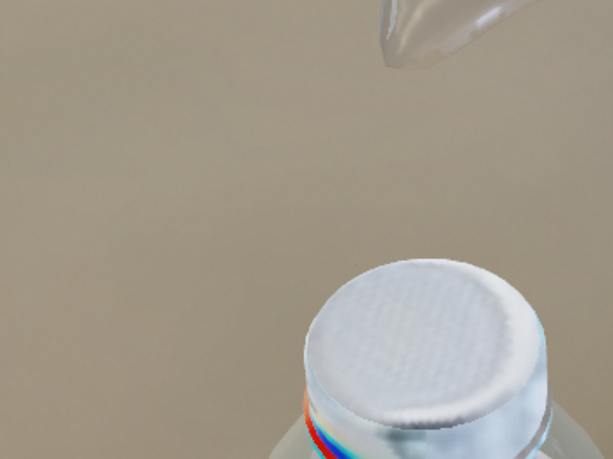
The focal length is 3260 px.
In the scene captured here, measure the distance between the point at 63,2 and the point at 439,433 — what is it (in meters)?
0.598

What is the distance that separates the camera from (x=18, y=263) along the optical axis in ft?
3.401

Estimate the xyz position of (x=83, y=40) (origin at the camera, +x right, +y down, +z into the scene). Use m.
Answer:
(-0.076, -0.064, 1.108)

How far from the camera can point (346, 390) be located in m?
0.550

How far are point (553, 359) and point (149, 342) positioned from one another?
125 millimetres

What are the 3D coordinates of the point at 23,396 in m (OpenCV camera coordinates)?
(-0.087, 0.051, 0.997)

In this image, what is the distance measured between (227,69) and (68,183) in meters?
0.072

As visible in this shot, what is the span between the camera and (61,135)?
1.076 m

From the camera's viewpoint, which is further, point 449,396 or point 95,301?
point 95,301

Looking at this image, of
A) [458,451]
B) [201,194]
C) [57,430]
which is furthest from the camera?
[201,194]

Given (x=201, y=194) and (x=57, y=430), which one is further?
(x=201, y=194)

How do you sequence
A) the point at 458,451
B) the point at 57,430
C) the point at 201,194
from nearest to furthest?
1. the point at 458,451
2. the point at 57,430
3. the point at 201,194

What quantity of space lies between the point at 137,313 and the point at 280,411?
2.45 inches

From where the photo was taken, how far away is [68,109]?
1.085 metres

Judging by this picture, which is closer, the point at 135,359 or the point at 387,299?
the point at 387,299

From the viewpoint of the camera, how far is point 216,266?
1030 mm

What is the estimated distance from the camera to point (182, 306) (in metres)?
1.019

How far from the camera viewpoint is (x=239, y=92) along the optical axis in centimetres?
108.5

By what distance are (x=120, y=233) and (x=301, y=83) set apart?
88 millimetres

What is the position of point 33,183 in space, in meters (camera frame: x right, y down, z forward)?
(-0.089, -0.015, 1.061)

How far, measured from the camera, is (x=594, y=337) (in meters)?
0.999

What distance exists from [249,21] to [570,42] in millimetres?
110

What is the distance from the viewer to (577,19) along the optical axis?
1.100m
